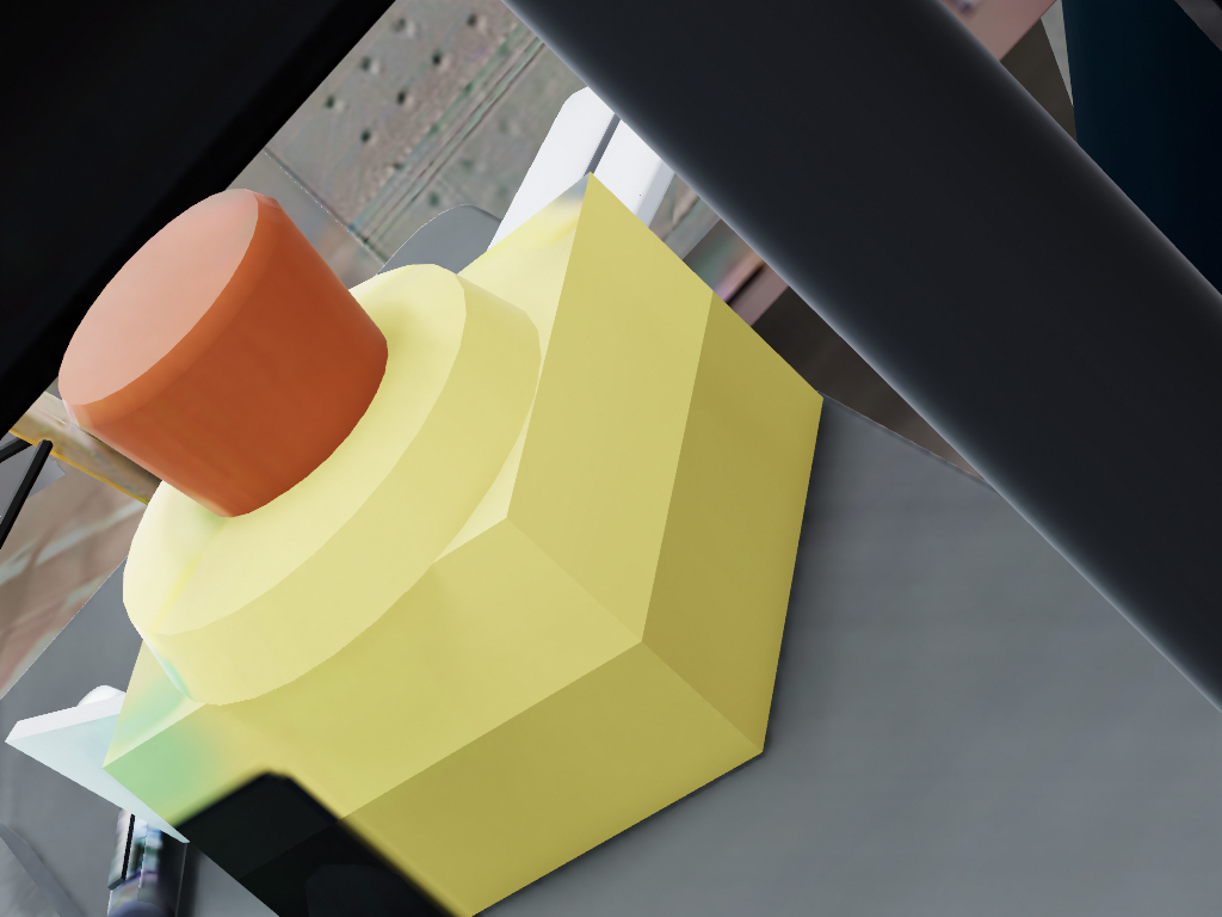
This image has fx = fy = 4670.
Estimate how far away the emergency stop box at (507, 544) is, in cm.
66.4
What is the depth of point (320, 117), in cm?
219.1
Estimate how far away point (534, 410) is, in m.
0.63
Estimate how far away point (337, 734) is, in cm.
64.5
